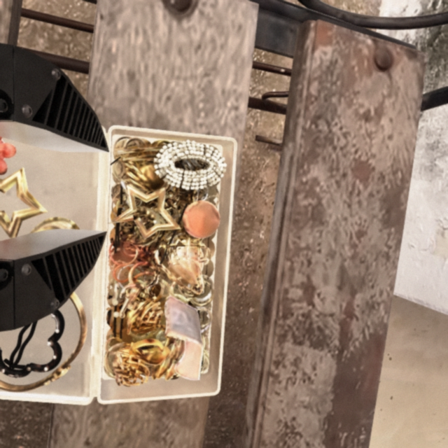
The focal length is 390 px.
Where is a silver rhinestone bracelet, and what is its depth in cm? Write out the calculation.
Location: (201, 178)
Edges: (157, 157), (222, 173)
Apparent span = sqrt((222 - 157)^2 + (173 - 157)^2) = 67 px
Physical span ≈ 3.8 cm
Depth = focal length * physical span / apparent span = 390 * 3.8 / 67 = 22.1 cm
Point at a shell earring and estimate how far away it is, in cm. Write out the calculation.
Location: (189, 257)
Edges: (177, 238), (189, 291)
Apparent span = sqrt((189 - 177)^2 + (291 - 238)^2) = 54 px
Physical span ≈ 3.4 cm
Depth = focal length * physical span / apparent span = 390 * 3.4 / 54 = 24.6 cm
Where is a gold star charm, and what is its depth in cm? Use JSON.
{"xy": [162, 191], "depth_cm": 22.5}
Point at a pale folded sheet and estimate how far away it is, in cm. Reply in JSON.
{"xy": [180, 325], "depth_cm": 23.0}
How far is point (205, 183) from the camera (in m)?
0.228
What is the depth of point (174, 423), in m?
0.258
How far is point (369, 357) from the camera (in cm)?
29.4
